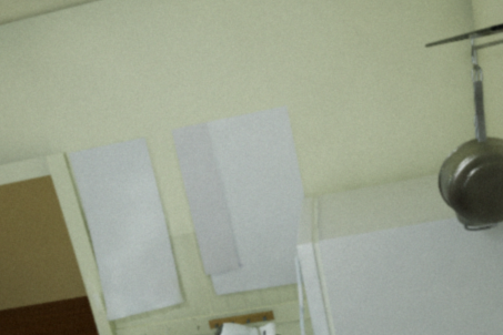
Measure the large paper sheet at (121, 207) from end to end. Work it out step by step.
True span: about 80.8 cm
Edges: (108, 145), (145, 311)
Span in pixels = sqrt((145 - 108)^2 + (311 - 145)^2) = 170 px
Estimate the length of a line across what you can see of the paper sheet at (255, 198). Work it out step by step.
True span: about 82.8 cm
Edges: (253, 112), (259, 288)
Span in pixels = sqrt((259 - 253)^2 + (288 - 112)^2) = 176 px
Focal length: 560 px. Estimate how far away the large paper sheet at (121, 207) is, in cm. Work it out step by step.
Depth = focal length * true span / span in pixels = 560 * 80.8 / 170 = 266.2 cm
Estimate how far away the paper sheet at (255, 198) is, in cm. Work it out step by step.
Depth = focal length * true span / span in pixels = 560 * 82.8 / 176 = 263.5 cm
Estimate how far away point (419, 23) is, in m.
2.317
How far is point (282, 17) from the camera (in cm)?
236.6
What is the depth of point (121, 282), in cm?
270.4
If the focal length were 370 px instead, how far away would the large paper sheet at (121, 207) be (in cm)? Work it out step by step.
Depth = focal length * true span / span in pixels = 370 * 80.8 / 170 = 175.9 cm
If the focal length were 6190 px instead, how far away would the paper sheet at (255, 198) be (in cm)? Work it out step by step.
Depth = focal length * true span / span in pixels = 6190 * 82.8 / 176 = 2912.1 cm
